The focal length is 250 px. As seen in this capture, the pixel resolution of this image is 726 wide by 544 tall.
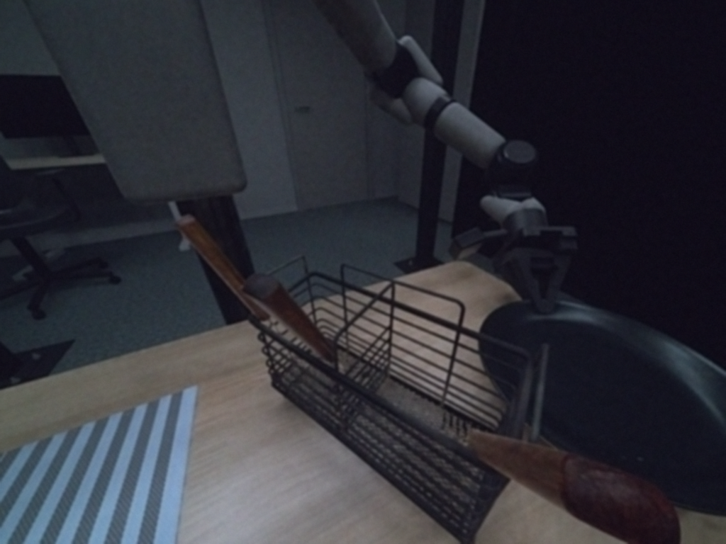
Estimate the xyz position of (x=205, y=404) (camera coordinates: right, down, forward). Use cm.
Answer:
(-17.3, 14.7, 27.5)

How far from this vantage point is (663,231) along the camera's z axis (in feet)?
2.627

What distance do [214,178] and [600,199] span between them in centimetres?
126.4

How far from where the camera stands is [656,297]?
2.809 feet

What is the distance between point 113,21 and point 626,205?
1.342 meters

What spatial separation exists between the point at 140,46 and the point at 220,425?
1.451ft

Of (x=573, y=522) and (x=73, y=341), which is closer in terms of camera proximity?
(x=573, y=522)

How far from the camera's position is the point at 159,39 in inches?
11.77

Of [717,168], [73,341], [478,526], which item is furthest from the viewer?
[73,341]

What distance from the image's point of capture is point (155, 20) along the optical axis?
0.956 feet

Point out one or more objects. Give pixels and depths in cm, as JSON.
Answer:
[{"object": "black wire utensil basket", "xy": [492, 486], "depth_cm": 11.5}, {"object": "fork", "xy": [629, 518], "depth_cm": 4.1}]

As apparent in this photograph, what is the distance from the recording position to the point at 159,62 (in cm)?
30.7

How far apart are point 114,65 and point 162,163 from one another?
0.108 metres

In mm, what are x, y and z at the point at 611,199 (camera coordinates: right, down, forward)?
(912, -267, 914)

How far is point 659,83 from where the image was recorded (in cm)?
75.6

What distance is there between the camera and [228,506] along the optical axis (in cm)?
20.0

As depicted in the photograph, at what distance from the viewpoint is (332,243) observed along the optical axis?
2109mm

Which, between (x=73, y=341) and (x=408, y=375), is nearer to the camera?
(x=408, y=375)
